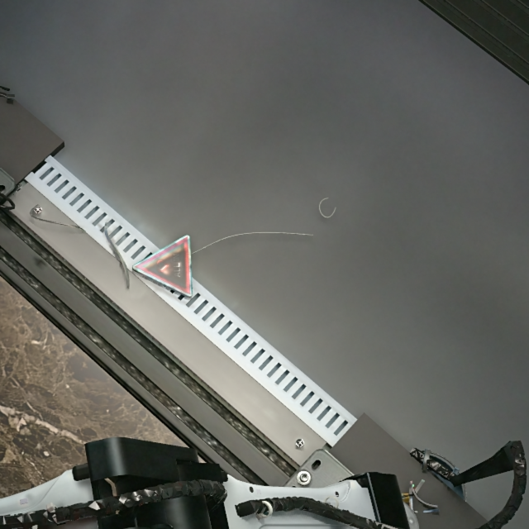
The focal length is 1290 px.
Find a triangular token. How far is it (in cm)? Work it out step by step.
Pixel: (157, 269)
Opposite edges: (132, 269), (190, 266)
Size in the image = √((190 − 132)² + (269 − 266)²) = 58 px
Real size ≈ 6.0 cm
Distance = focal length × real size / size in the image = 1290 × 6.0 / 58 = 133.4 cm
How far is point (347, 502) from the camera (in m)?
1.059
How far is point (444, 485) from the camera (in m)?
1.258
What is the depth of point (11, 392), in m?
1.265
